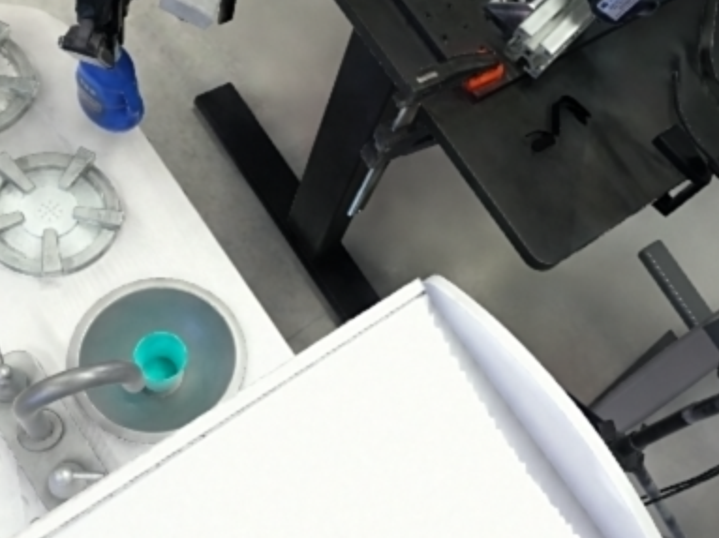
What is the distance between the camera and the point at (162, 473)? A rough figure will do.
48 centimeters

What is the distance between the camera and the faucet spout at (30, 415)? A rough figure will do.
71 centimeters

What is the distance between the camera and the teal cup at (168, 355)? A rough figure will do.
93 centimeters

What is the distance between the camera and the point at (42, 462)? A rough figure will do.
81 centimeters

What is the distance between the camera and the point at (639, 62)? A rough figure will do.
81 centimeters

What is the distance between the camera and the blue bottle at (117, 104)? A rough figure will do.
87 centimeters

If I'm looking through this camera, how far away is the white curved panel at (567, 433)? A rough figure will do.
48 centimeters

